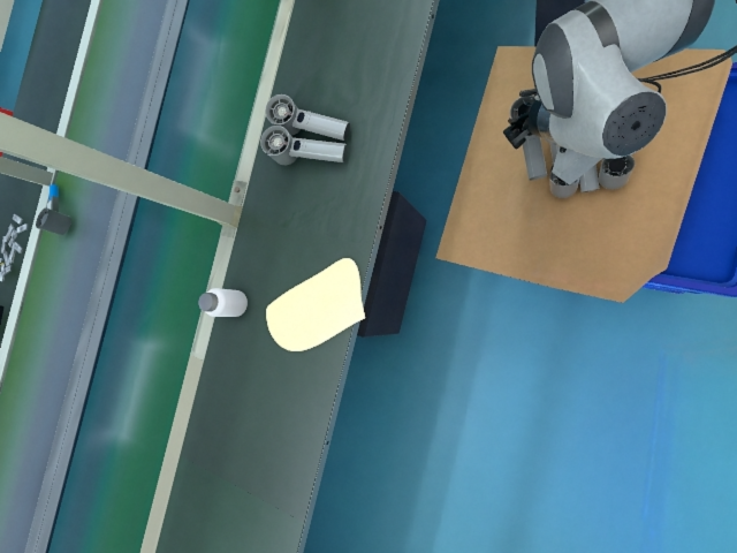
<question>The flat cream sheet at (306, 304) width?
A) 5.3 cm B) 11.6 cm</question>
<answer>B)</answer>
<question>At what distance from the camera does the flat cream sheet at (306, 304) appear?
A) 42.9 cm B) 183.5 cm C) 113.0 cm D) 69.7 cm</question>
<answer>D)</answer>
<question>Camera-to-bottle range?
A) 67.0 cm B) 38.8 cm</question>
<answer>A)</answer>
